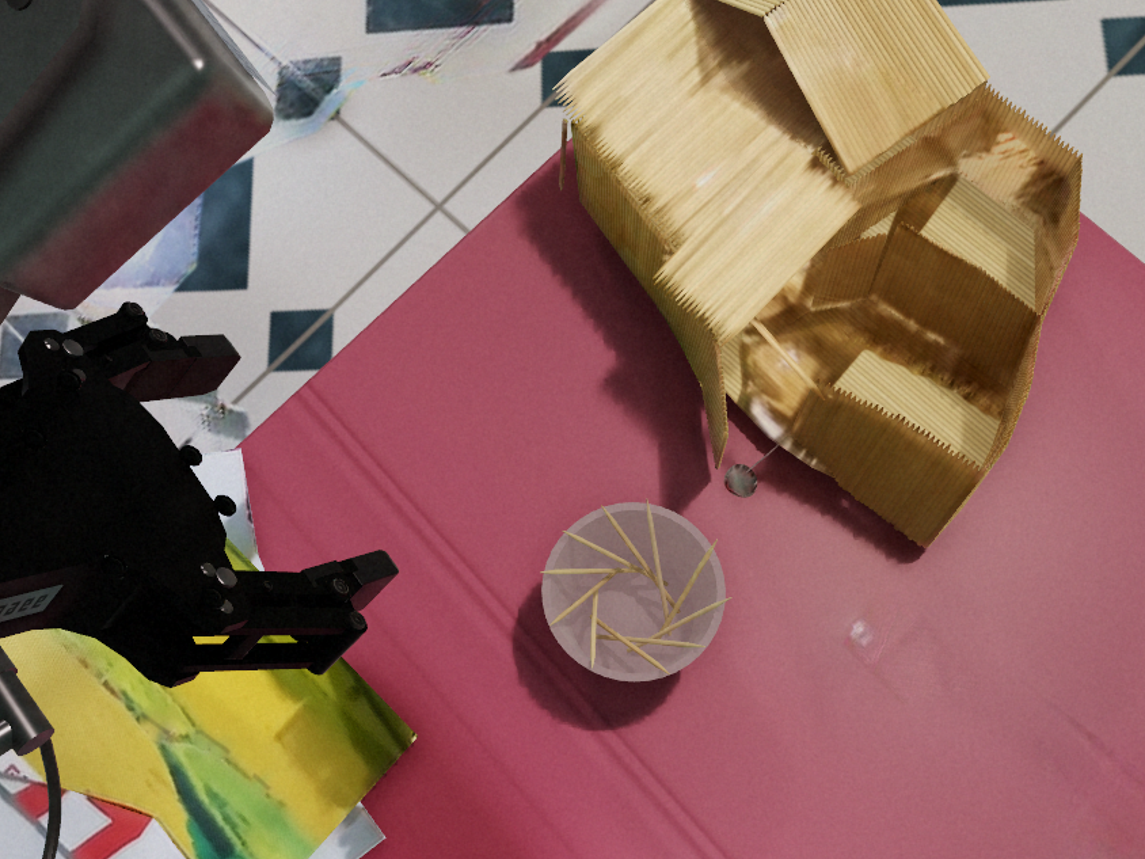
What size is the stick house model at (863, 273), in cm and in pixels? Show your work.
Real size ≈ 21.9 cm
Edges: (637, 16), (1009, 440)
Size in pixels = √((1009 − 637)² + (440 − 16)²) = 564 px
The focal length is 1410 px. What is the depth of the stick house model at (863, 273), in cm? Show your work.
Distance from the camera = focal length × real size ÷ size in pixels = 1410 × 21.9 ÷ 564 = 54.7 cm
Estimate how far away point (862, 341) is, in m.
0.56
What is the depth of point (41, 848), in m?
0.56
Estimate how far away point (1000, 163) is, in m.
0.55
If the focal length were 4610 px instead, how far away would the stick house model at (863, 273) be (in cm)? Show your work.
Distance from the camera = focal length × real size ÷ size in pixels = 4610 × 21.9 ÷ 564 = 179.0 cm
